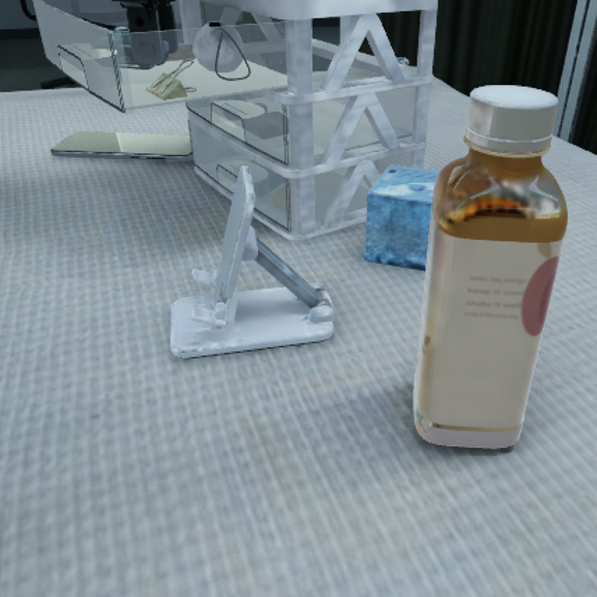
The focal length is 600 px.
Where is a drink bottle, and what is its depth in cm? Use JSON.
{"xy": [483, 385], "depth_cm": 30.9}
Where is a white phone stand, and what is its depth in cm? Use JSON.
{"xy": [282, 315], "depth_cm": 42.6}
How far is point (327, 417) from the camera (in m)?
0.354
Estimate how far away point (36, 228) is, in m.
0.547
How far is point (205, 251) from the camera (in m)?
0.520
